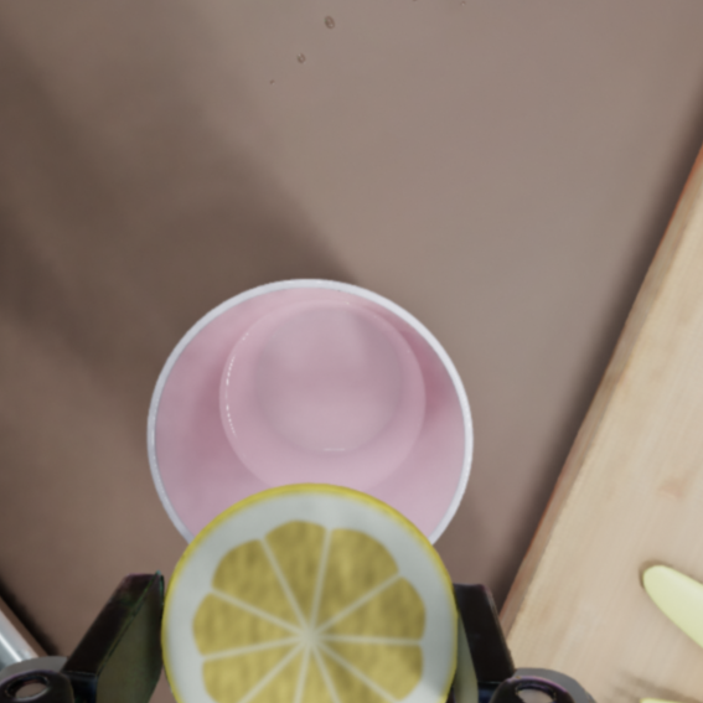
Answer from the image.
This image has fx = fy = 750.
**How far from the camera would you say the yellow knife at x=689, y=600 is? [centimeters]**
~24.4cm

**Depth-wise, which is further back, the spot at pixel x=273, y=634 or the spot at pixel x=133, y=123?**
The spot at pixel x=133, y=123

**Tell me if the spot at pixel x=696, y=404 is nearer to the camera than 9.7cm. (yes/no)**
No

**What's the distance to the spot at pixel x=469, y=693 from the camera position? [centimeters]**
~12.7cm

**Distance of the spot at pixel x=424, y=461 from the lens? [centimeters]**
~20.9cm

**From this vantage point, how far off is the spot at pixel x=561, y=511? [centimeters]**
~24.6cm

